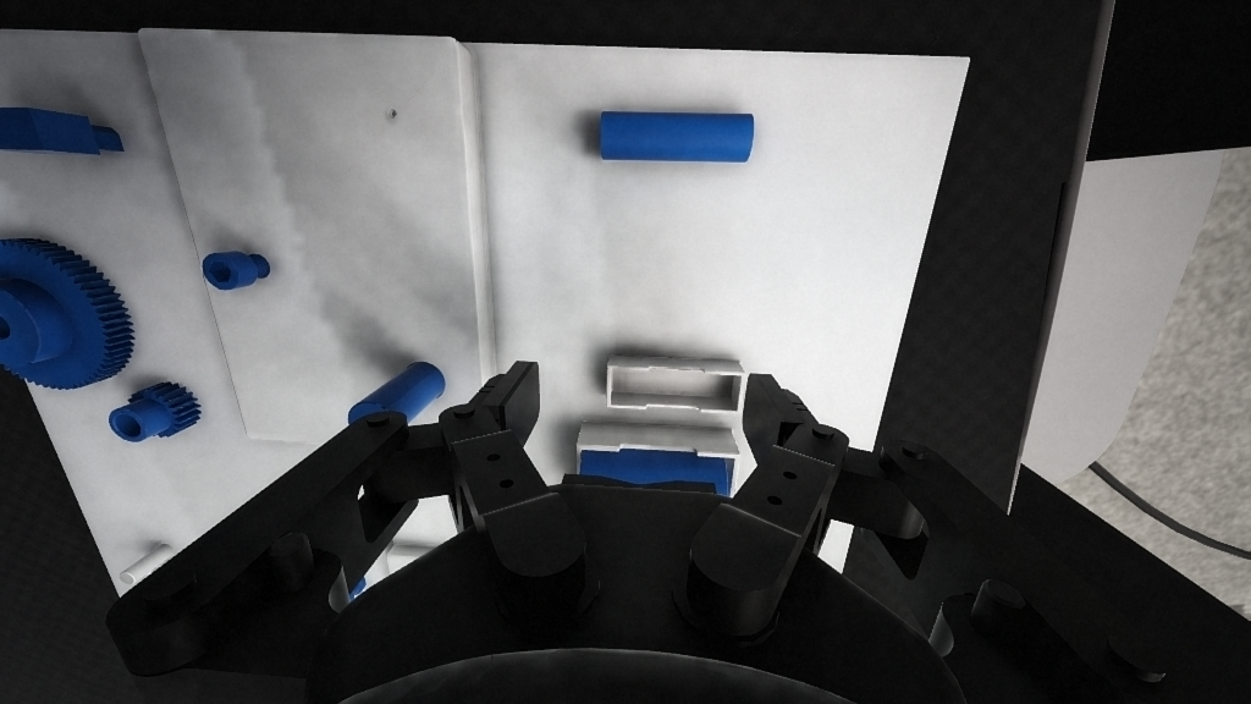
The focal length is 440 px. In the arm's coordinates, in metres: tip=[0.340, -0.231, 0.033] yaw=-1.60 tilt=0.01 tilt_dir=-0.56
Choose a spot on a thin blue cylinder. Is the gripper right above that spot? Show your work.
Thin blue cylinder: pixel (616, 136)
Going straight down, the gripper lands at: (642, 361)
Gap right in the picture ≈ -0.012 m
Gap up in the picture ≈ 0.084 m
Picture right, in the arm's axes = (cos(yaw), sin(yaw)) = (cos(-1.60), sin(-1.60)) = (-0.029, -1.000)
Picture up, in the arm's axes = (-sin(yaw), cos(yaw)) = (1.000, -0.029)
Move = gap right × picture right + gap up × picture up = -0.012 × (-0.029, -1.000) + 0.084 × (1.000, -0.029) = (0.084, 0.010) m
Target = tip + move = (0.340, -0.231) + (0.084, 0.010) = (0.424, -0.221) m
Length of the move = √(0.084² + 0.010²) = 0.085 m
Lined up (within 0.02 m)? 0.085 ≥ 0.02, so no
